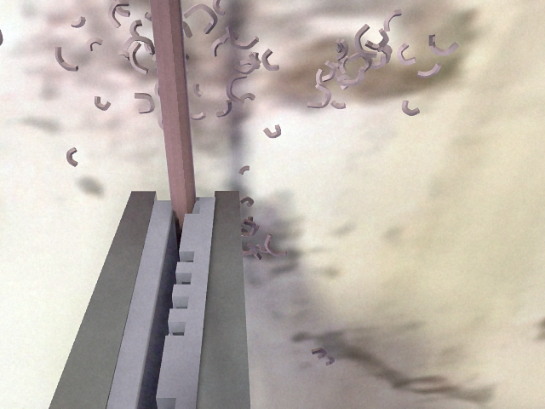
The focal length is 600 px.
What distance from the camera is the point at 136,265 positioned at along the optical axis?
7.5 centimetres

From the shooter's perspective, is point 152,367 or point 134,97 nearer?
point 152,367

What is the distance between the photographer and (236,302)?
0.070 metres

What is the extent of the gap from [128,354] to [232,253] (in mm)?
19

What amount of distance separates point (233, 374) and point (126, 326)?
0.014 m

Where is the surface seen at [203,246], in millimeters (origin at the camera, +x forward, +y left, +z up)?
(78, 9, -5)

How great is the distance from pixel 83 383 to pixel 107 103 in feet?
0.173

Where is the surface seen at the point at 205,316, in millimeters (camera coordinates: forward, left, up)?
(68, 8, -13)

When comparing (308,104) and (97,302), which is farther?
(308,104)

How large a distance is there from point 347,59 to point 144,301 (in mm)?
52

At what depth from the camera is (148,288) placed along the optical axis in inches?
2.84

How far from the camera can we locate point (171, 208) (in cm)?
8.5

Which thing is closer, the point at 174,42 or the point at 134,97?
the point at 174,42

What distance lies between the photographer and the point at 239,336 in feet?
0.216

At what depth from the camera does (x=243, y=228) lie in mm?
115

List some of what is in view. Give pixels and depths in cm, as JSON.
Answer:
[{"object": "thin wooden stick", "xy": [160, 13], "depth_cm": 6.9}]

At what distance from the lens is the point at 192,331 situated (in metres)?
0.066

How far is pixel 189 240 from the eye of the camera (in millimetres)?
79
